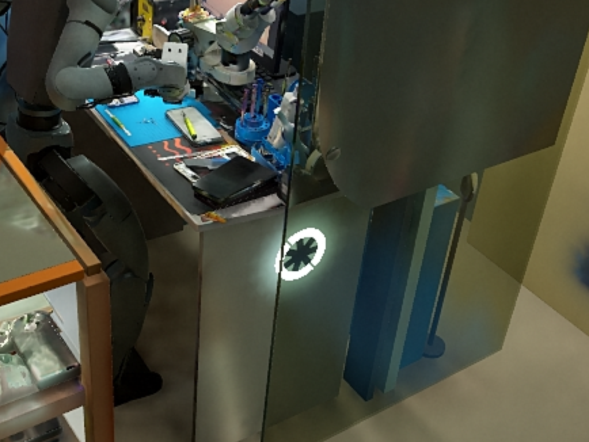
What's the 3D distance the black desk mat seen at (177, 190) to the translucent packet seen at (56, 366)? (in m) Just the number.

0.45

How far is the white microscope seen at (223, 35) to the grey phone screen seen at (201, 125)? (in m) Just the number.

0.20

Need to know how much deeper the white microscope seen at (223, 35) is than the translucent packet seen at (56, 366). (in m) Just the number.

0.46

